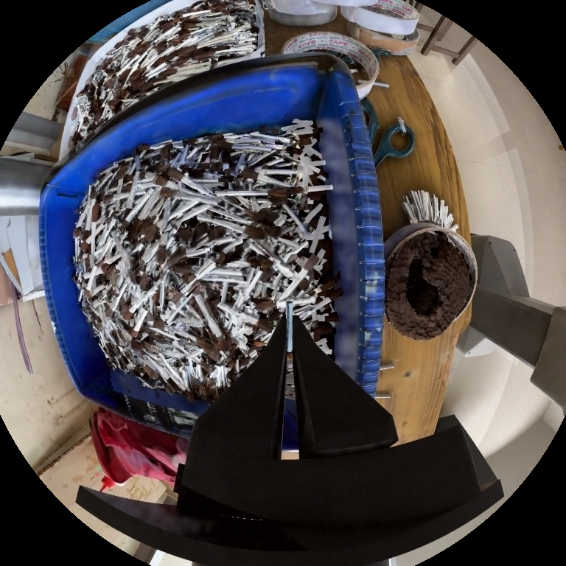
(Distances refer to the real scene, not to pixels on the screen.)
The spot at pixel column 336, row 270 to the spot at pixel column 426, row 203, how far? Answer: About 9.5 centimeters
The spot at pixel column 368, row 438 to the spot at pixel column 364, row 413, how far? Answer: About 0.7 centimeters
The spot at pixel column 276, row 299 to the spot at pixel column 393, row 113, how far? Answer: About 19.5 centimeters
So how far away from us is the spot at pixel column 336, row 270 in this picture? Answer: About 14.5 centimeters
Are the camera and the spot at pixel column 368, row 438 less than 2 centimeters apart? Answer: Nope
Camera distance of the spot at pixel column 393, row 113? Answer: About 13.4 centimeters
